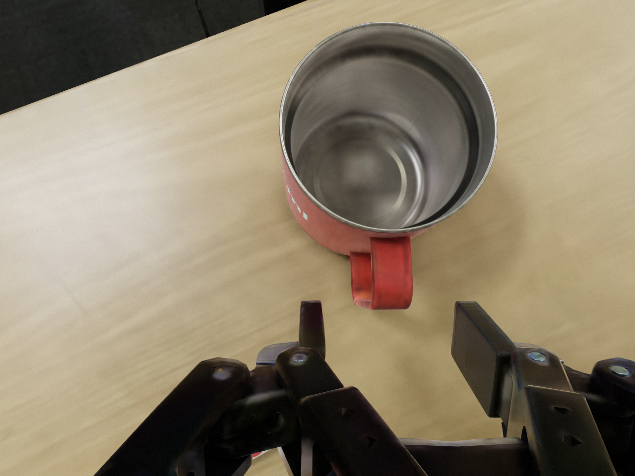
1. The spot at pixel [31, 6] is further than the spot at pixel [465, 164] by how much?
0.867 metres
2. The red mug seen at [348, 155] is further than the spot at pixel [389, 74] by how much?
0.047 metres
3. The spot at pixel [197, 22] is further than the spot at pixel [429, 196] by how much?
0.827 metres
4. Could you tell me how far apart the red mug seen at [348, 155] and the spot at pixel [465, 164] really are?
0.079 metres
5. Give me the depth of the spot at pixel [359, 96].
0.242 metres
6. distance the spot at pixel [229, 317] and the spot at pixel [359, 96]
0.138 metres
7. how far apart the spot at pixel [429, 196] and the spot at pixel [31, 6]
1.195 metres
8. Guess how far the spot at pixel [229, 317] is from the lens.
0.261 metres
